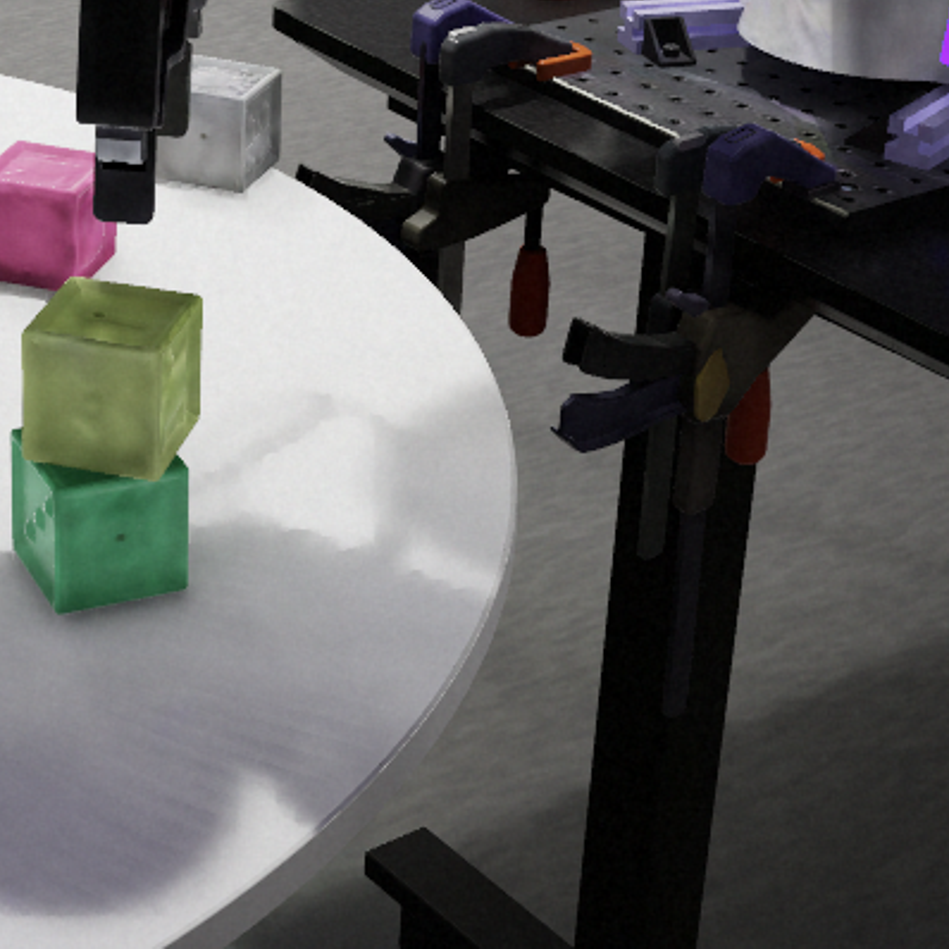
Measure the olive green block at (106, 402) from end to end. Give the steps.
Actual size ≈ 7.4 cm
Edges: (97, 471), (123, 283)
Apparent size = √((123 − 97)² + (471 − 283)²) = 190 px
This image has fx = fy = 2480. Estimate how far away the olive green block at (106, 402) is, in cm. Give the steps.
Distance from the camera = focal length × actual size ÷ apparent size = 2480 × 7.4 ÷ 190 = 96.6 cm
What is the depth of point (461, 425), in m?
1.083
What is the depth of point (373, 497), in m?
1.023
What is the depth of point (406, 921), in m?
1.829
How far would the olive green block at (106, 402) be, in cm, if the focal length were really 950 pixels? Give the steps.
Distance from the camera = focal length × actual size ÷ apparent size = 950 × 7.4 ÷ 190 = 37.0 cm
